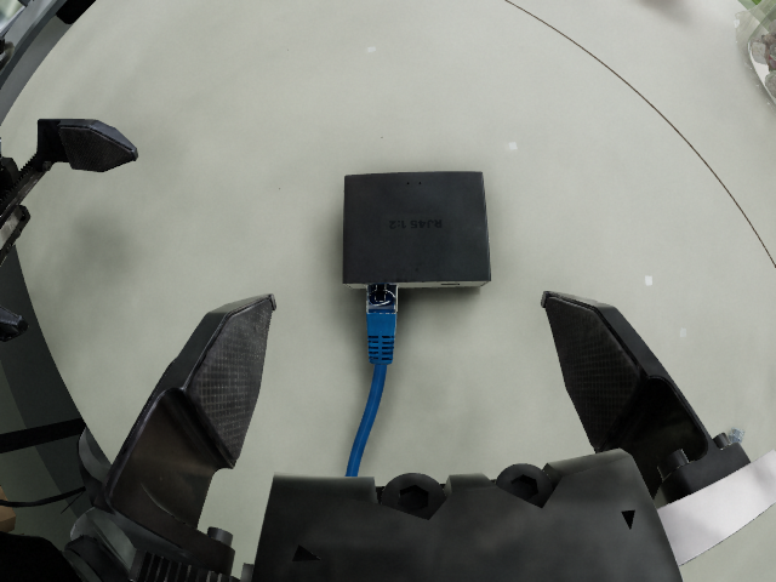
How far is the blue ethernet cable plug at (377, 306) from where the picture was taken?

Approx. 13.4cm.

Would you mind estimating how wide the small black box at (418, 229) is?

Approx. 5.6cm.

